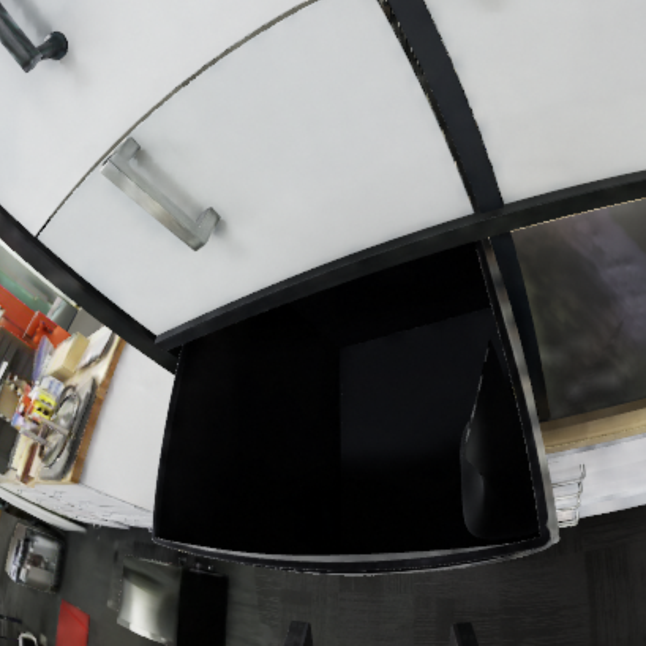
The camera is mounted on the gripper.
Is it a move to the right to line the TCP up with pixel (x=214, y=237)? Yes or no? No.
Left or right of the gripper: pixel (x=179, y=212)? Hmm, left.
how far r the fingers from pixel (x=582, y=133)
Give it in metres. About 0.28 m.
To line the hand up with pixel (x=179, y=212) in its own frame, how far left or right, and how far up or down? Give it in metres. You'd move 0.13 m left and 0.20 m up.
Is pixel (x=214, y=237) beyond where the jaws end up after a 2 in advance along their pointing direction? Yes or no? Yes.
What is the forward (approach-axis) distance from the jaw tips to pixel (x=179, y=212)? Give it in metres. Still 0.09 m.
